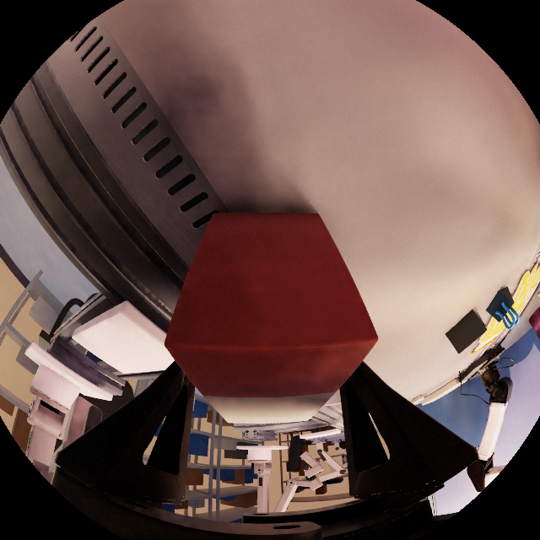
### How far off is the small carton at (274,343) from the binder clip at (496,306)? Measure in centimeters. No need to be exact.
Roughly 32 centimeters

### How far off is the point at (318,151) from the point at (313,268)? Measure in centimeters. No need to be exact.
Roughly 5 centimeters

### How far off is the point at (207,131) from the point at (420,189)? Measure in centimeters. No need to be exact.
Roughly 11 centimeters

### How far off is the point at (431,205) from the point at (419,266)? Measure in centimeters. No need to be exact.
Roughly 5 centimeters

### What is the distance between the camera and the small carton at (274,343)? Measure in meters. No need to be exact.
Roughly 0.04 meters

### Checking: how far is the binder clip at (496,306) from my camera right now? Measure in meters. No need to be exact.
Roughly 0.16 meters

